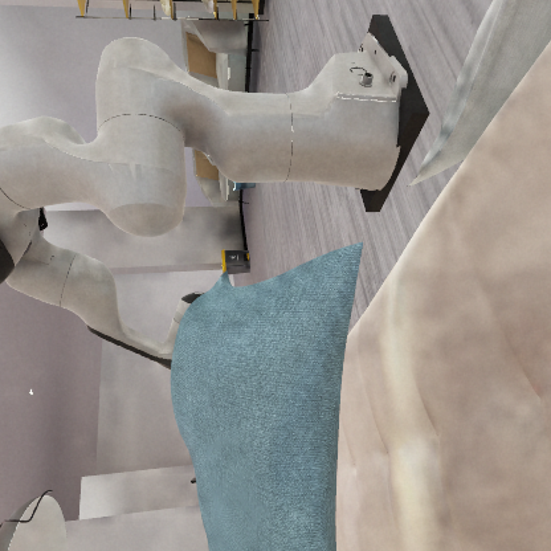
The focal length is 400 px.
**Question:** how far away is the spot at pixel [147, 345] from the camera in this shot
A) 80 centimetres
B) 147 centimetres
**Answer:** A)

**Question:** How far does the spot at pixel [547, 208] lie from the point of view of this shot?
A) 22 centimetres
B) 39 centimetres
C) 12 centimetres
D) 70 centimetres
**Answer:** B)

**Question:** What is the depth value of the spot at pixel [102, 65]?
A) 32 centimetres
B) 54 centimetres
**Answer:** B)

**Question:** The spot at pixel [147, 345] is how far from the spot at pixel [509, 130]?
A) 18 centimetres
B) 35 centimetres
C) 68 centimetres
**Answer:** C)

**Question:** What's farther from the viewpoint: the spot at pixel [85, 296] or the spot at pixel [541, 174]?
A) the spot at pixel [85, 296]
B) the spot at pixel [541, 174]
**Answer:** A)

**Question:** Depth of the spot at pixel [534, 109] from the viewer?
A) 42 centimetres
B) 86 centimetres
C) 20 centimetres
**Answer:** A)

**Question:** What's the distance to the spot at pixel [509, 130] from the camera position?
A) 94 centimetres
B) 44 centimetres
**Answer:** B)

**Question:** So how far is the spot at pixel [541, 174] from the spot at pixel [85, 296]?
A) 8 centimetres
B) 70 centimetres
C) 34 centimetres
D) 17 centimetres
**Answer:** B)

